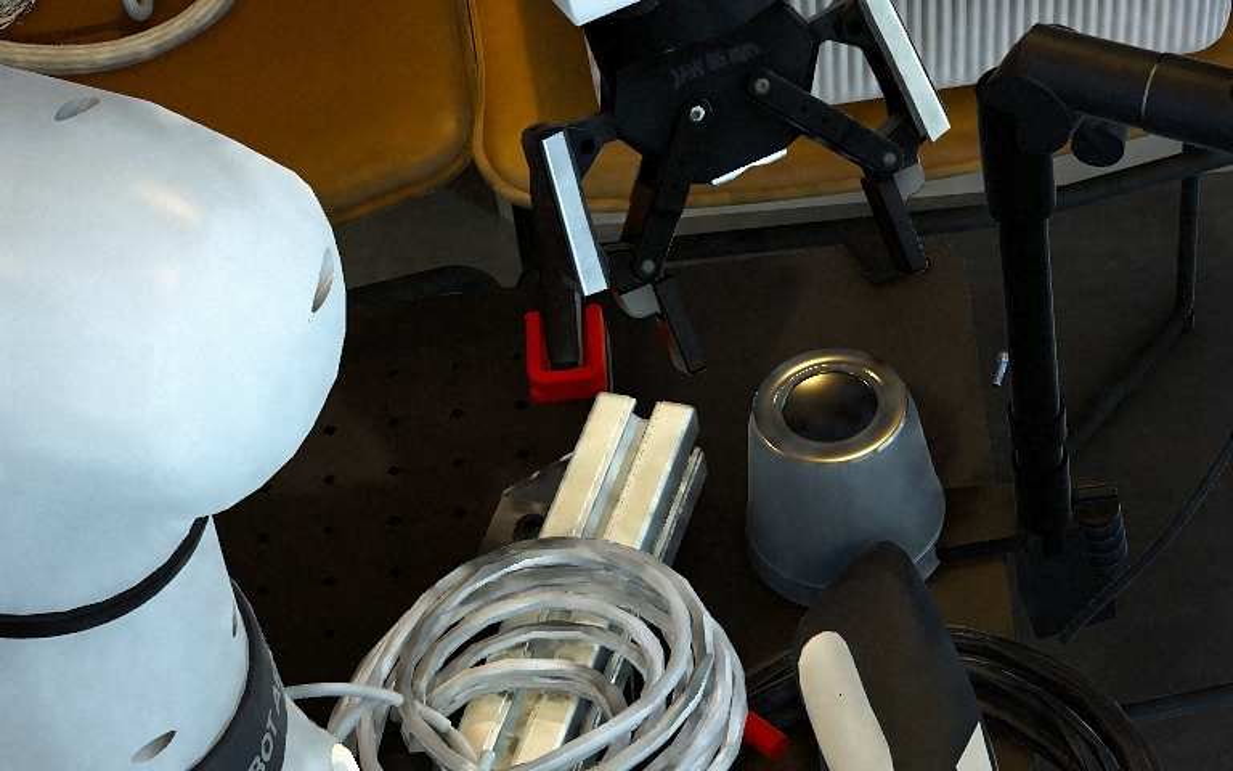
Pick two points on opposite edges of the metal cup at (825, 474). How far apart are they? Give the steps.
Actual span ≈ 6.8 cm
Edge pixels: (748, 493), (927, 451)
Span in pixels = sqrt((927 - 748)^2 + (493 - 451)^2) = 184 px
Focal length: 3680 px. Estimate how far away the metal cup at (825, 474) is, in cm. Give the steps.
Distance = focal length * actual span / span in pixels = 3680 * 6.8 / 184 = 136.0 cm
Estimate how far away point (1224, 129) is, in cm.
116.6
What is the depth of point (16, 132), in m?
0.934
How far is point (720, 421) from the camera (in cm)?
143.1
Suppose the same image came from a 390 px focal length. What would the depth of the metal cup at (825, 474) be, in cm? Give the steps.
Distance = focal length * actual span / span in pixels = 390 * 6.8 / 184 = 14.4 cm
